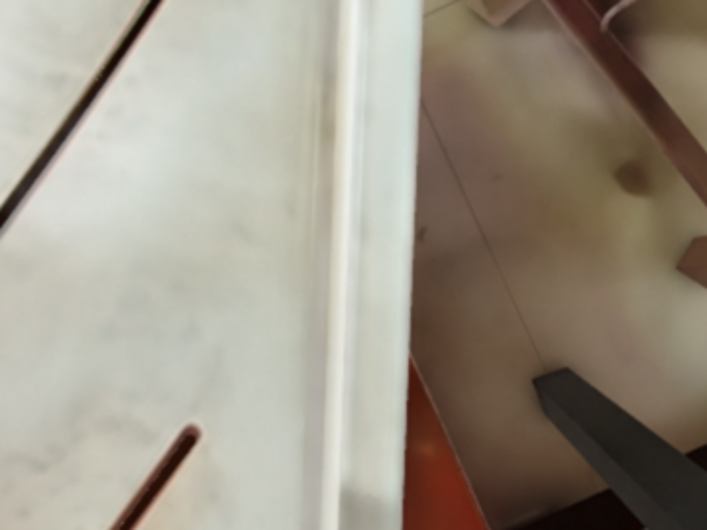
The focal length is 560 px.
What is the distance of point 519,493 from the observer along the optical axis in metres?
0.70

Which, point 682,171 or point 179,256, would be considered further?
point 682,171

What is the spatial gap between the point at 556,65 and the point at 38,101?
2.017ft

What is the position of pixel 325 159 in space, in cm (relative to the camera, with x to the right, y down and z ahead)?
(-0.8, -3.1, 16.1)

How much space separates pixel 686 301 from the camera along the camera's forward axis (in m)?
0.67

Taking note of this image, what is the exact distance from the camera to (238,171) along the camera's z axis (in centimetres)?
16.4

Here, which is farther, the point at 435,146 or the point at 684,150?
the point at 435,146

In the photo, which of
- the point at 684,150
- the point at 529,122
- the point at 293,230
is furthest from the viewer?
the point at 529,122

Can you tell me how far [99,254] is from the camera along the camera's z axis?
169 mm

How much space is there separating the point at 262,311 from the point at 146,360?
39 millimetres

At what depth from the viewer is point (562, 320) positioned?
0.68 meters

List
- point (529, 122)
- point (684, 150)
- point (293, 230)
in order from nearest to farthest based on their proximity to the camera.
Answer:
point (293, 230) < point (684, 150) < point (529, 122)

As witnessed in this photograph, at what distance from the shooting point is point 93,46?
0.17 m

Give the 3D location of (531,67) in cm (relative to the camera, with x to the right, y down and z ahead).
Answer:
(20.8, -23.2, 65.0)

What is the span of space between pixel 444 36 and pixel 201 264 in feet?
1.88

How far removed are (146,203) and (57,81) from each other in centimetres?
4.6

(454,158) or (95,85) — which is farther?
(454,158)

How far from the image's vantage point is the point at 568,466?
0.70 meters

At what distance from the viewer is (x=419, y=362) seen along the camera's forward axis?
688 mm

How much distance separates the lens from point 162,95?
0.537 feet

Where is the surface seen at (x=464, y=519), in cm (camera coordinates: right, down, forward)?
(3.5, 8.0, 18.3)

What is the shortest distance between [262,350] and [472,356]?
21.67 inches

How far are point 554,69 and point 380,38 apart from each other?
608 millimetres
